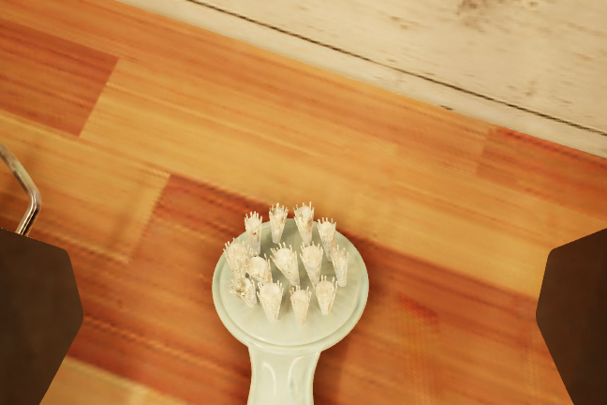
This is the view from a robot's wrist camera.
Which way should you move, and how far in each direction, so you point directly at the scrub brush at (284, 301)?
0.8 centimeters to the left and 4.9 centimeters down

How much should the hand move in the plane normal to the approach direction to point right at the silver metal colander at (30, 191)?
6.9 centimeters to the left and 2.1 centimeters down

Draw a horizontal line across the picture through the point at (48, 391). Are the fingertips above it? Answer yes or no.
yes

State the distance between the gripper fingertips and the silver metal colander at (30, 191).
~9.5 centimeters

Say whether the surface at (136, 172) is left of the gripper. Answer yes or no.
yes

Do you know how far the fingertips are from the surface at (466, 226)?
~10.6 centimeters

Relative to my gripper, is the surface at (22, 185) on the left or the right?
left

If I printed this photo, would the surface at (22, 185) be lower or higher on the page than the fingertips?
higher

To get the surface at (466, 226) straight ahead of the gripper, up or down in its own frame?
down

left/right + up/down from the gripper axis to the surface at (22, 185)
7.1 centimeters to the left and 2.0 centimeters down

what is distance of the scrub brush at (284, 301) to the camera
~15.5 centimeters

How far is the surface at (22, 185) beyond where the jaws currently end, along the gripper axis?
~6.4 centimeters

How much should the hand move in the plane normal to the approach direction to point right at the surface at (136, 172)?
5.4 centimeters to the left and 3.3 centimeters down

